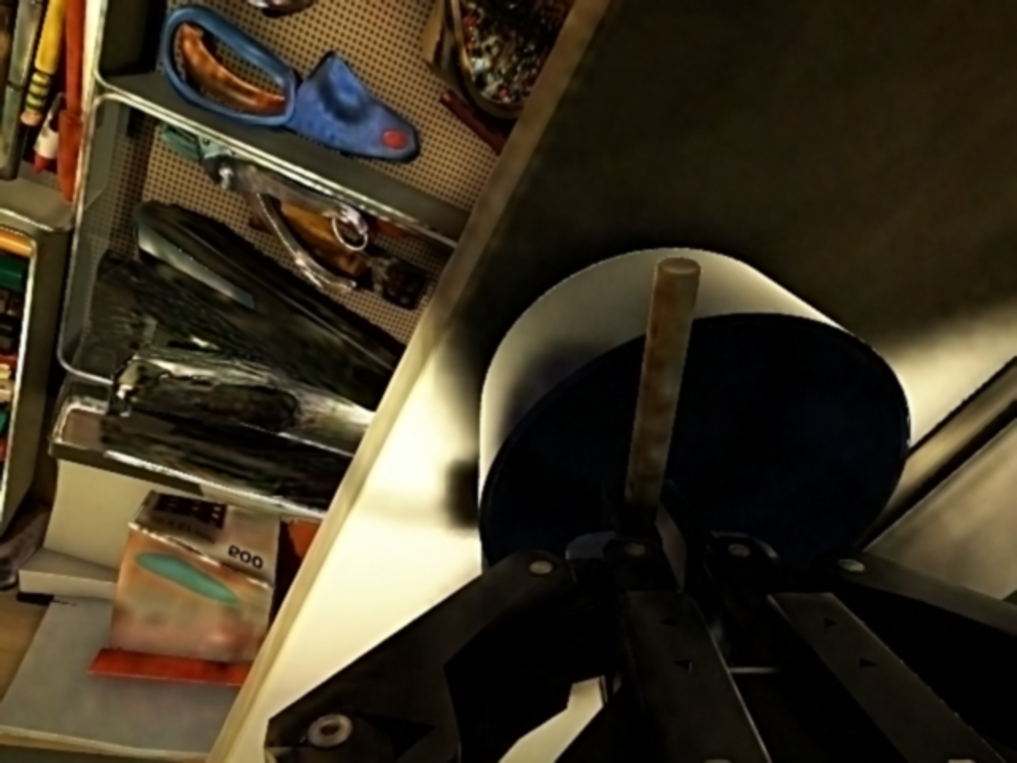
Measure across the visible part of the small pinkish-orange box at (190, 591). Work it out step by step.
Actual span ≈ 11.3 cm
Endpoints: (173, 680), (208, 502)
Span in the image = √((208 − 173)² + (680 − 502)²) = 181 px
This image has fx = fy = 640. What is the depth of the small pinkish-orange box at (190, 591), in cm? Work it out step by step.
Depth = focal length × actual span ÷ span in the image = 640 × 11.3 ÷ 181 = 40.0 cm
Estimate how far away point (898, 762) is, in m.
0.07
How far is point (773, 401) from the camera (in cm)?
20.3
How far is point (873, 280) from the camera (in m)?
0.19
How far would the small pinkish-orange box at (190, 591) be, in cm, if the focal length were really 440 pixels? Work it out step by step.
Depth = focal length × actual span ÷ span in the image = 440 × 11.3 ÷ 181 = 27.5 cm
